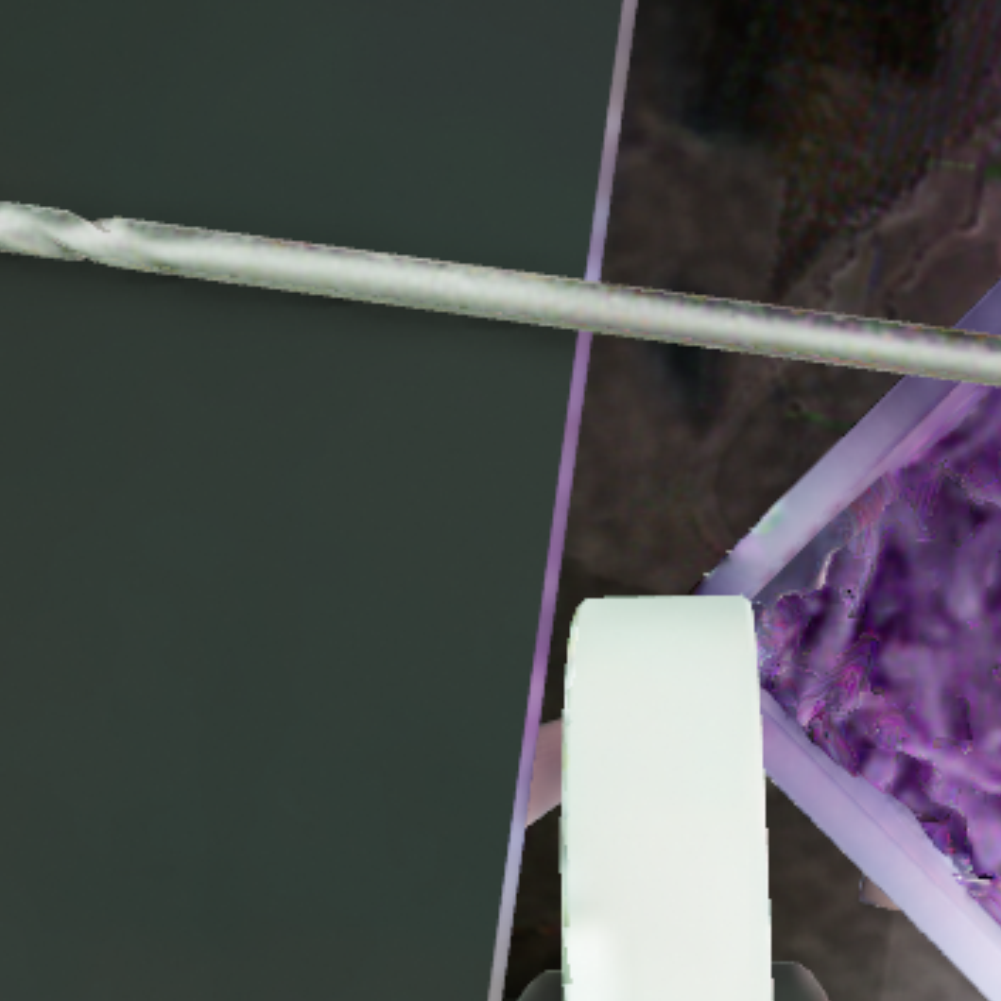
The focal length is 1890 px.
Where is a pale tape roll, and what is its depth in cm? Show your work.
Position in the image: (687, 999)
Edge pixels: (561, 965), (770, 958)
Size in the image = sqrt((770 - 561)**2 + (965 - 958)**2) = 209 px
Actual size ~ 1.1 cm
Distance from the camera = focal length * actual size / size in the image = 1890 * 1.1 / 209 = 9.9 cm
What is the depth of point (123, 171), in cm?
20.4
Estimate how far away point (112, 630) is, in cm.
20.8
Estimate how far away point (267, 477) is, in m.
0.205
